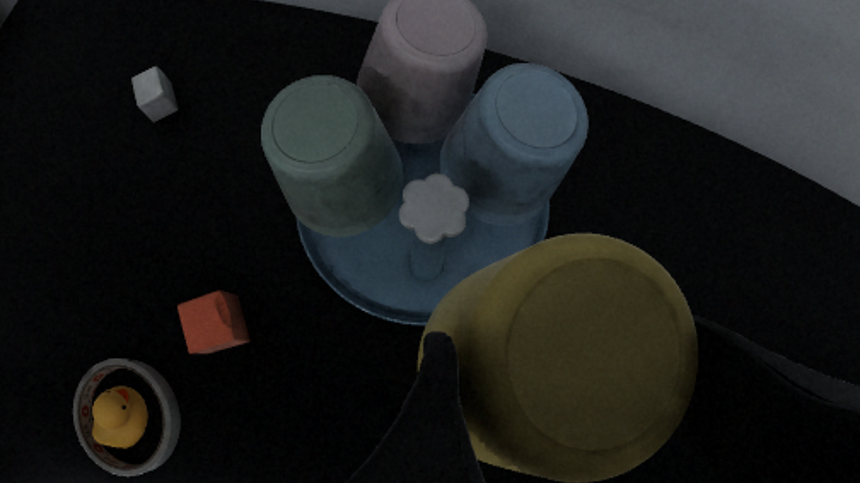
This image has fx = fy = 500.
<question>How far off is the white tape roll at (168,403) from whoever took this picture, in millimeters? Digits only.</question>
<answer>325</answer>
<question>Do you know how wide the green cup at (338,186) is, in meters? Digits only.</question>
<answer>0.061</answer>
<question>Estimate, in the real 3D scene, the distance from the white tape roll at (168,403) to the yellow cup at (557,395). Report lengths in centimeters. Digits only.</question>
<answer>30.5</answer>
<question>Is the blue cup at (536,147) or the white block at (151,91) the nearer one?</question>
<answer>blue cup</answer>
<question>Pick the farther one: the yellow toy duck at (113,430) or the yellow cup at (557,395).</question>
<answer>yellow toy duck</answer>
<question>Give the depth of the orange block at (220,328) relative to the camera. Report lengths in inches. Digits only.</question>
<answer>12.5</answer>
